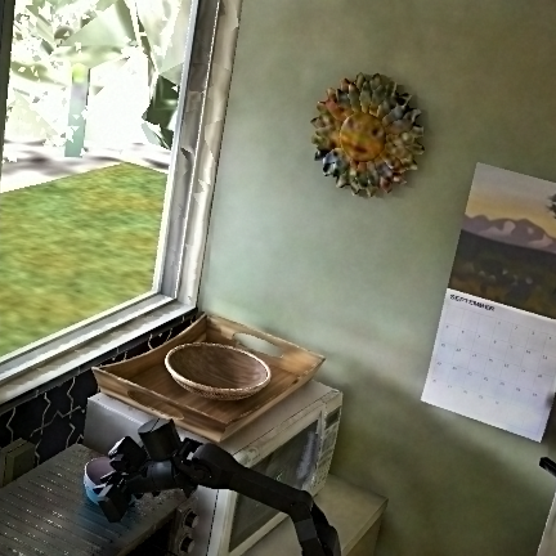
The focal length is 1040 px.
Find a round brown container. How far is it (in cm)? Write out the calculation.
Position in the image: (243, 368)
Endpoints: (164, 361), (268, 382)
Size in pixels = sqrt((268 - 164)**2 + (382 - 361)**2) = 106 px
Actual size ~ 24.7 cm
Depth = focal length * actual size / size in pixels = 1040 * 24.7 / 106 = 242.3 cm
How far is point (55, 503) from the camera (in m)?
2.039
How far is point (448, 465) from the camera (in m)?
2.632
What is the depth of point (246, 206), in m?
2.753
